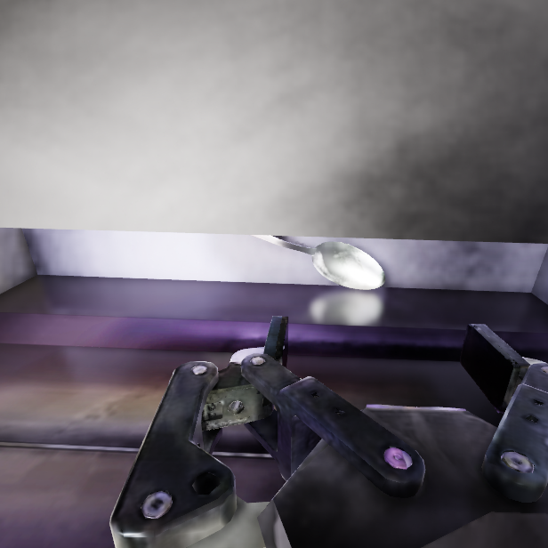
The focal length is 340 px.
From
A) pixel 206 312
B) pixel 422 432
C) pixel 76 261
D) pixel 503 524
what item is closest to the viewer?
pixel 503 524

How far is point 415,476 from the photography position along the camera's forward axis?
6.3 cm

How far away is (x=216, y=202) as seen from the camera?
0.171 m

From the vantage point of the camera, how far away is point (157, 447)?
78mm

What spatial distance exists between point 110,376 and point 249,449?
97 millimetres

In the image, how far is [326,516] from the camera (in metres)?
0.062

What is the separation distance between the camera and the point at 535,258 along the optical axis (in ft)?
0.845

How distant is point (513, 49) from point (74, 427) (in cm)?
25.6

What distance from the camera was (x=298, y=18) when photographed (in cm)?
15.0

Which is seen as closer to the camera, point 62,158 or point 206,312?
point 62,158

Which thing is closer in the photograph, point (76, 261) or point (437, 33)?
point (437, 33)

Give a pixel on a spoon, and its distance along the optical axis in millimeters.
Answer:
(363, 276), 274 millimeters

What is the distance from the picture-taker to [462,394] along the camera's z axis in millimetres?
171

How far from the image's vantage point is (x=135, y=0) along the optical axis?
15.5 cm

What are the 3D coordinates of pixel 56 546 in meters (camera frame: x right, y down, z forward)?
(-0.069, 0.089, 0.106)

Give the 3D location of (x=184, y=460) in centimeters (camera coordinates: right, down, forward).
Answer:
(-2.0, 4.3, 7.4)

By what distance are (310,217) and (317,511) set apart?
0.129 meters

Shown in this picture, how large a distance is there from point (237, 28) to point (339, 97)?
5.0cm
